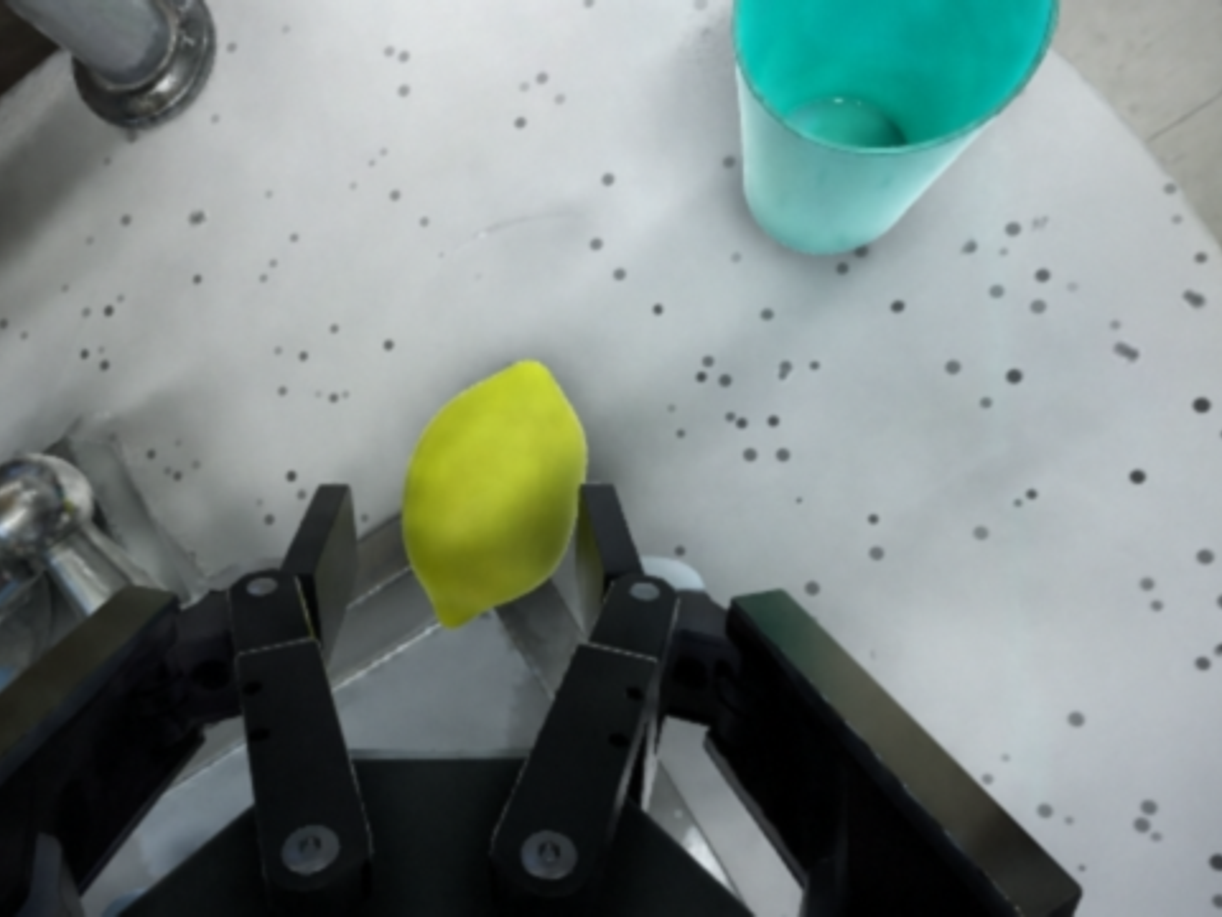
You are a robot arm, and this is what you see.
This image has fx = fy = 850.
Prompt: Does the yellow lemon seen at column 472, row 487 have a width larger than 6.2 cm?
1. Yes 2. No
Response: 2. No

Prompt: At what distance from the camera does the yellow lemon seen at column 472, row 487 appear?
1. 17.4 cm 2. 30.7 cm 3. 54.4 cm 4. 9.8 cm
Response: 1. 17.4 cm

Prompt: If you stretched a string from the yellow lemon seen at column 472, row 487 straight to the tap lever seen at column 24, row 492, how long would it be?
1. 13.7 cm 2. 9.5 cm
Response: 2. 9.5 cm

